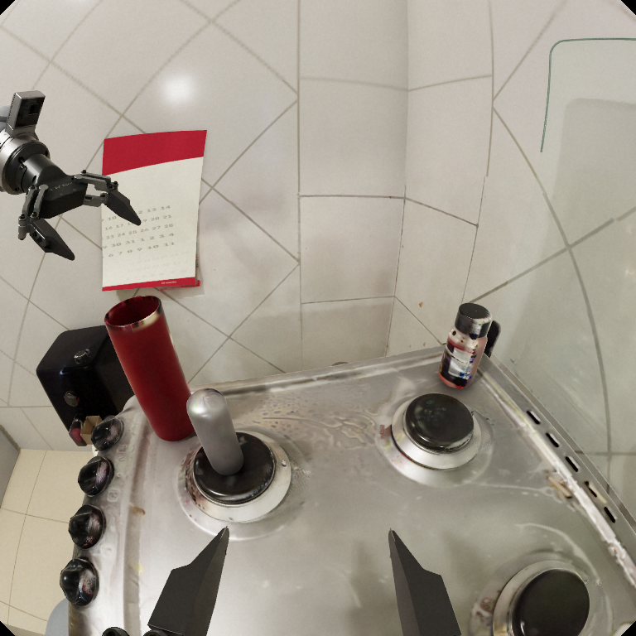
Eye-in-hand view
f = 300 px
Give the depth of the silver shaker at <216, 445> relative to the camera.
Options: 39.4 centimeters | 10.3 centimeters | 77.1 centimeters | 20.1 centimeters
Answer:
20.1 centimeters
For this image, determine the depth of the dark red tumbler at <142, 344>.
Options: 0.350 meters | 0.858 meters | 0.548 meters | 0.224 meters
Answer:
0.224 meters
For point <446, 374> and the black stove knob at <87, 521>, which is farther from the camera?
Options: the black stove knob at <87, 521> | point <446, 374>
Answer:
point <446, 374>
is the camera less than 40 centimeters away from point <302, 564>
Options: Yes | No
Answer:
Yes
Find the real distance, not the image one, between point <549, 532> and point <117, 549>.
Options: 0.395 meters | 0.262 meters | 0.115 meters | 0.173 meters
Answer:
0.395 meters
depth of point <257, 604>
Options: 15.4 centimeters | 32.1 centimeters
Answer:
15.4 centimeters
